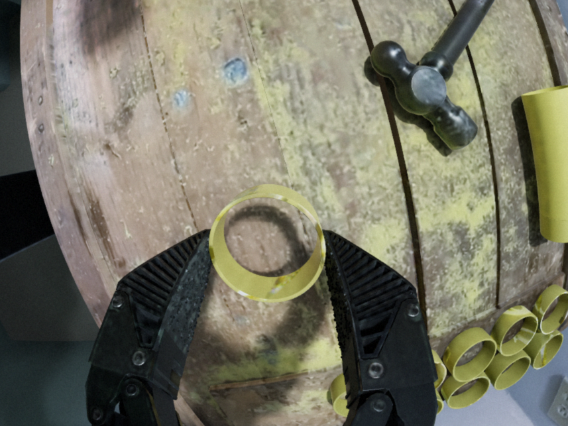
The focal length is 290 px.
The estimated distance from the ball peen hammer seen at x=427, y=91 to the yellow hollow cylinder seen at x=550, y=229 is 16.6 cm.
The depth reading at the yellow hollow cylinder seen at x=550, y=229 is 17.1 cm.
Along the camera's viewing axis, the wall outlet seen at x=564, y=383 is 27.6 cm out.
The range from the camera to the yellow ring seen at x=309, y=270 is 13.6 cm.
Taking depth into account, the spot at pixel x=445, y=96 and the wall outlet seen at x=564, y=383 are 57.1 cm apart.
